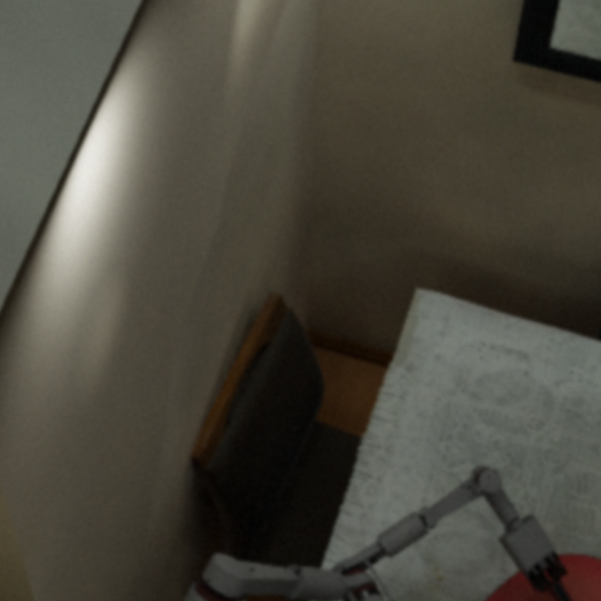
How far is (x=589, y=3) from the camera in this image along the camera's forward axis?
373.1 centimetres

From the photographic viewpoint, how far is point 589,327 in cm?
478.8

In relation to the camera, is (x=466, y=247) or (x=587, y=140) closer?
(x=587, y=140)

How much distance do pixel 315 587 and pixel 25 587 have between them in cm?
85.6

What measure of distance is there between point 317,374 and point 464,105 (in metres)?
0.737

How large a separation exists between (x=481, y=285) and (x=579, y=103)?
0.856 meters

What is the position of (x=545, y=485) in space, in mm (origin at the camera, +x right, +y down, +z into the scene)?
(557, 419, 4251)

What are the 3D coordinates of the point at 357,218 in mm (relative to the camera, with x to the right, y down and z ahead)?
(145, -206, 4691)

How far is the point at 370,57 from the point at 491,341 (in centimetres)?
77.1

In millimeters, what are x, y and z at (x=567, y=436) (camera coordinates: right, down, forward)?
(616, 314, 4313)

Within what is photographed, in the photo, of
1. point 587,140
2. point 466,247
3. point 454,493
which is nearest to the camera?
point 454,493

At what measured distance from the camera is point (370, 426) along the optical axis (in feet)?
14.165

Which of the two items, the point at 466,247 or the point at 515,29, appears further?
the point at 466,247

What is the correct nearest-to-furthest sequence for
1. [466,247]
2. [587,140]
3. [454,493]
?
[454,493] → [587,140] → [466,247]

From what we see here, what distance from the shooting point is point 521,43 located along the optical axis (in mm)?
3896

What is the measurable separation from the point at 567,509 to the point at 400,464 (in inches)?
15.34

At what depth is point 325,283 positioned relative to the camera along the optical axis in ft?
16.449

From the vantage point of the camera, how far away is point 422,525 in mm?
3800

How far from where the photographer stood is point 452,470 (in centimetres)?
426.5

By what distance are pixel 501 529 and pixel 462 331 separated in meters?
0.510

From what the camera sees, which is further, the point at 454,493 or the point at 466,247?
the point at 466,247

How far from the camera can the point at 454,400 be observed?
4355 millimetres

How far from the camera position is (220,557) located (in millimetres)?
3495
